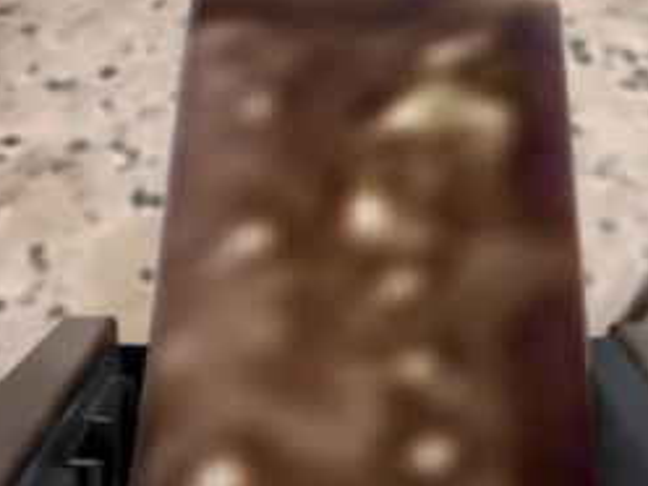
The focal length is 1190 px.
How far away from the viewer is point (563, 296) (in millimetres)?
78

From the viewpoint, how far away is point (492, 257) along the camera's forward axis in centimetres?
7.9

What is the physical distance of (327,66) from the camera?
8.8 centimetres

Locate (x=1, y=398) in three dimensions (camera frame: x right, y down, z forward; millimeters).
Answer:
(-18, 9, 67)

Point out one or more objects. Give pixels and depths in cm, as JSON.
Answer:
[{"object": "brown block", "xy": [361, 236], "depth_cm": 8.0}]

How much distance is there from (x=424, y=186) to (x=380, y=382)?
1.6 cm

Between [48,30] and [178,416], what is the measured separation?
12.2 centimetres

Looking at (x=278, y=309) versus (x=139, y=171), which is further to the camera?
(x=139, y=171)

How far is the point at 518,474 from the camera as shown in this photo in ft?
0.23

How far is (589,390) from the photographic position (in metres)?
0.07

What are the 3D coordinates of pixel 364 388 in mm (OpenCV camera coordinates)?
(3, 9, 73)

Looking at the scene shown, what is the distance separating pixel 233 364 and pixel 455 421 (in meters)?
0.01

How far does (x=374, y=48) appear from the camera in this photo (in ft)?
0.29

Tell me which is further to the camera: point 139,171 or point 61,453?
point 139,171

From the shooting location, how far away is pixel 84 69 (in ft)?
0.58

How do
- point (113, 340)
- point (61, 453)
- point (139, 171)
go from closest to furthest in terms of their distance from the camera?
point (61, 453) → point (113, 340) → point (139, 171)

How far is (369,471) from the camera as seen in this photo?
70 millimetres
